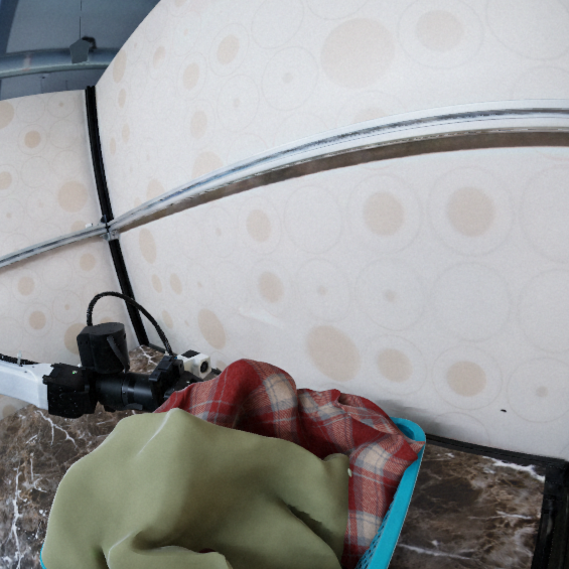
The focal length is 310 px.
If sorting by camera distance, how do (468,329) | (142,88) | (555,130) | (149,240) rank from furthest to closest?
(149,240) → (142,88) → (468,329) → (555,130)

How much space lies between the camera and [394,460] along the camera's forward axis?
0.242m

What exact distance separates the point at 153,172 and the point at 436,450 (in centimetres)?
80.8

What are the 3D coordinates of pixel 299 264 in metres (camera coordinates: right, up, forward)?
(0.024, 0.032, 0.492)

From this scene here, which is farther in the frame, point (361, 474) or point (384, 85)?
point (384, 85)

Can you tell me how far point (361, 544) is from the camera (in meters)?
0.203

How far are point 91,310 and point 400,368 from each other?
0.473 m

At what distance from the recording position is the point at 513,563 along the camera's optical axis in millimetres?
160

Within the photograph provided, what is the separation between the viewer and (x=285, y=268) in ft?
1.687

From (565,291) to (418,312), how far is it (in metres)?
0.196

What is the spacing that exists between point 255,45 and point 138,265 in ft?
2.321

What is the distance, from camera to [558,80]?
0.182m

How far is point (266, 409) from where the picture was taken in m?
0.332

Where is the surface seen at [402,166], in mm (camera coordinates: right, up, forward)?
(140, 144, 339)

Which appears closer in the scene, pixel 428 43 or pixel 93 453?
pixel 93 453

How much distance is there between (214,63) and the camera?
464mm

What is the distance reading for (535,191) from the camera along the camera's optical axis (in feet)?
0.805
